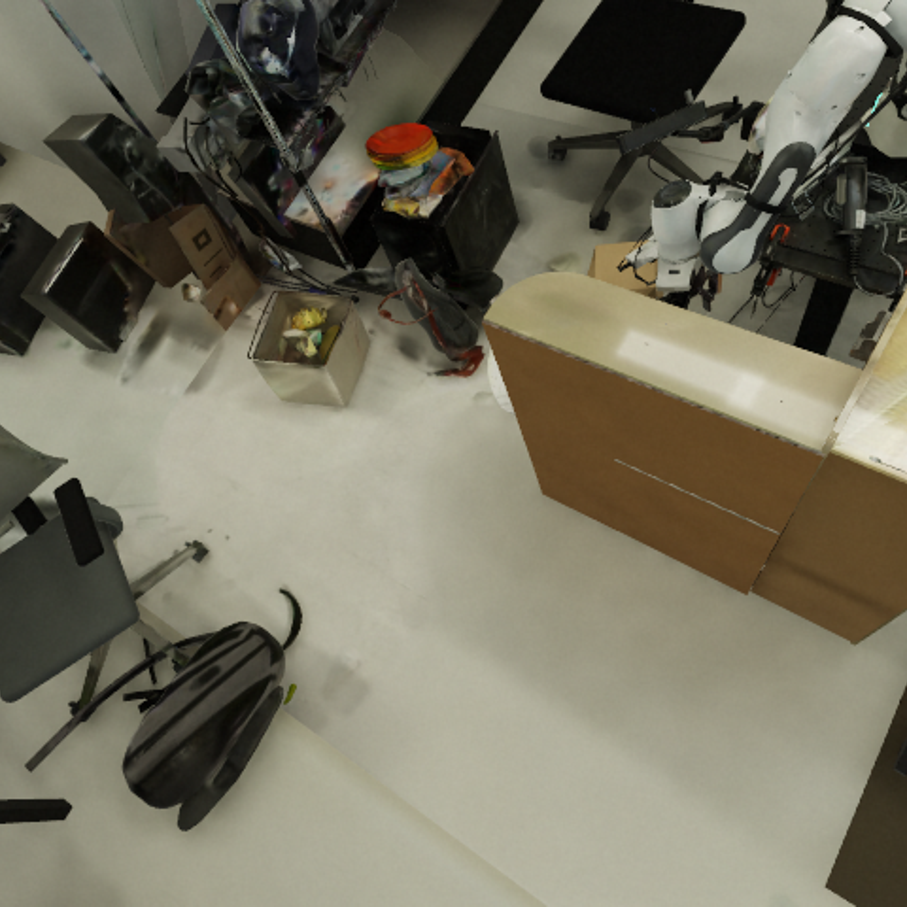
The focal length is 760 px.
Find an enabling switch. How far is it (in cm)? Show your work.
Location: (853, 191)
Edge pixels: (848, 275), (852, 156)
Span in pixels = √((852 − 848)² + (275 − 156)²) = 119 px
Actual span ≈ 25.3 cm
Depth = focal length × actual span / span in pixels = 760 × 25.3 / 119 = 161.6 cm
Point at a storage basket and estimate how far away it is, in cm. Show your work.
Location: (297, 388)
Edge pixels: (303, 404), (314, 293)
Span in pixels = √((314 − 303)² + (404 − 293)²) = 112 px
Actual span ≈ 39.8 cm
Depth = focal length × actual span / span in pixels = 760 × 39.8 / 112 = 270.1 cm
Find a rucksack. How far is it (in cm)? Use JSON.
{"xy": [169, 758], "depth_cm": 213.9}
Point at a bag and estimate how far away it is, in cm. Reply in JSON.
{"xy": [454, 337], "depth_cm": 242.0}
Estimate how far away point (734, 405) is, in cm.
126.5
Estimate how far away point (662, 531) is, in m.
1.992
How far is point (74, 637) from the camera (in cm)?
207.9
